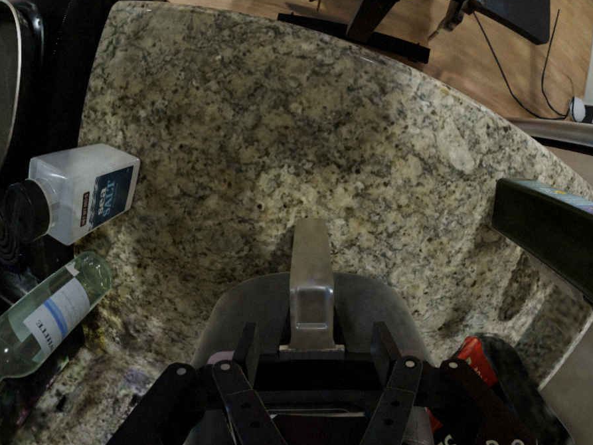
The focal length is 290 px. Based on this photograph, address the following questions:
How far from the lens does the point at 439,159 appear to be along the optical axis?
31.3cm

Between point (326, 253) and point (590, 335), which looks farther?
point (590, 335)

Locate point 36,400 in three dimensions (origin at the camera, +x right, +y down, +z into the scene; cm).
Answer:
(-43.2, 28.9, 27.8)

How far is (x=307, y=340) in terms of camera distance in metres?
0.20

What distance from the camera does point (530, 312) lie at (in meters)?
0.39

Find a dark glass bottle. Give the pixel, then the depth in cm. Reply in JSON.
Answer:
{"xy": [570, 236], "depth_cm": 18.5}

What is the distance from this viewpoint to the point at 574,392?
24.8 cm

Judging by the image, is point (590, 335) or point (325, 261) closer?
point (325, 261)

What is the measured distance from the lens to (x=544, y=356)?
33.0 cm

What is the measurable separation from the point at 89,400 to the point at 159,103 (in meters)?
0.49

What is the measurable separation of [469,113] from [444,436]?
456 millimetres

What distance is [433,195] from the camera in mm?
327

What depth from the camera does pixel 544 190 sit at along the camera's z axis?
0.24 metres

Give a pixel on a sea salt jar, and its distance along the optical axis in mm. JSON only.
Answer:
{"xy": [75, 180], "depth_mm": 207}

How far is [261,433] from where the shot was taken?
0.07 meters

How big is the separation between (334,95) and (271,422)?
0.30 metres

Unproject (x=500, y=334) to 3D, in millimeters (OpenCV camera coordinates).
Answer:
(359, 198, 400)

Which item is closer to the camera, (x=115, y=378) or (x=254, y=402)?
(x=254, y=402)

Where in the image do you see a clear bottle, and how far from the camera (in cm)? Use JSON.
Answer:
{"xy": [48, 323], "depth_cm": 23.6}

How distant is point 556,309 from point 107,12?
2.716ft
